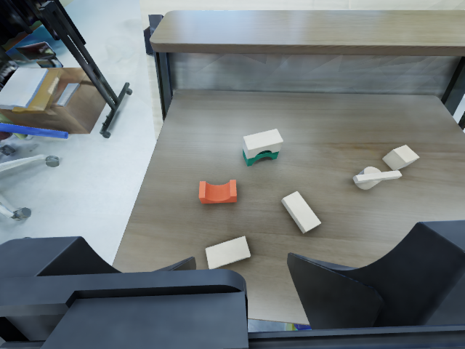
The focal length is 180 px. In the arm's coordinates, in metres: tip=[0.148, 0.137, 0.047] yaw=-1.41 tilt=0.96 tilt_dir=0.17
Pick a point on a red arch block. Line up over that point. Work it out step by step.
Red arch block: at (223, 192)
Going straight down, the gripper lands at: (240, 267)
Error right in the picture ≈ -0.022 m
Error up in the picture ≈ 0.113 m
Picture right, in the arm's axes = (cos(yaw), sin(yaw)) = (cos(-1.41), sin(-1.41)) = (0.160, -0.987)
Picture up, in the arm's axes = (-sin(yaw), cos(yaw)) = (0.987, 0.160)
Move = error right × picture right + error up × picture up = -0.022 × (0.160, -0.987) + 0.113 × (0.987, 0.160) = (0.108, 0.040) m
Target = tip + move = (0.148, 0.137) + (0.108, 0.040) = (0.256, 0.177) m
Distance to move = √(0.108² + 0.040²) = 0.115 m
Lined up to begin with (within 0.02 m)? 0.115 ≥ 0.02, so no
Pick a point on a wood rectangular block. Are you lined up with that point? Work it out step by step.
Wood rectangular block: at (295, 207)
Going straight down, the gripper lands at: (240, 267)
Error right in the picture ≈ 0.091 m
Error up in the picture ≈ 0.080 m
Picture right, in the arm's axes = (cos(yaw), sin(yaw)) = (cos(-1.41), sin(-1.41)) = (0.160, -0.987)
Picture up, in the arm's axes = (-sin(yaw), cos(yaw)) = (0.987, 0.160)
Move = error right × picture right + error up × picture up = 0.091 × (0.160, -0.987) + 0.080 × (0.987, 0.160) = (0.094, -0.077) m
Target = tip + move = (0.148, 0.137) + (0.094, -0.077) = (0.242, 0.060) m
Distance to move = √(0.094² + (-0.077)²) = 0.122 m
Lined up (within 0.02 m)? 0.122 ≥ 0.02, so no
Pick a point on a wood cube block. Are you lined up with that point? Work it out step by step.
Wood cube block: at (397, 158)
Going straight down, the gripper lands at: (240, 267)
Error right in the picture ≈ 0.283 m
Error up in the picture ≈ 0.160 m
Picture right, in the arm's axes = (cos(yaw), sin(yaw)) = (cos(-1.41), sin(-1.41)) = (0.160, -0.987)
Picture up, in the arm's axes = (-sin(yaw), cos(yaw)) = (0.987, 0.160)
Move = error right × picture right + error up × picture up = 0.283 × (0.160, -0.987) + 0.160 × (0.987, 0.160) = (0.203, -0.254) m
Target = tip + move = (0.148, 0.137) + (0.203, -0.254) = (0.351, -0.117) m
Distance to move = √(0.203² + (-0.254)²) = 0.325 m
Lined up (within 0.02 m)? 0.325 ≥ 0.02, so no
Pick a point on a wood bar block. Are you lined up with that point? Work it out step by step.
Wood bar block: at (387, 177)
Going straight down, the gripper lands at: (240, 267)
Error right in the picture ≈ 0.233 m
Error up in the picture ≈ 0.115 m
Picture right, in the arm's axes = (cos(yaw), sin(yaw)) = (cos(-1.41), sin(-1.41)) = (0.160, -0.987)
Picture up, in the arm's axes = (-sin(yaw), cos(yaw)) = (0.987, 0.160)
Move = error right × picture right + error up × picture up = 0.233 × (0.160, -0.987) + 0.115 × (0.987, 0.160) = (0.151, -0.212) m
Target = tip + move = (0.148, 0.137) + (0.151, -0.212) = (0.299, -0.075) m
Distance to move = √(0.151² + (-0.212)²) = 0.260 m
Lined up (within 0.02 m)? 0.260 ≥ 0.02, so no
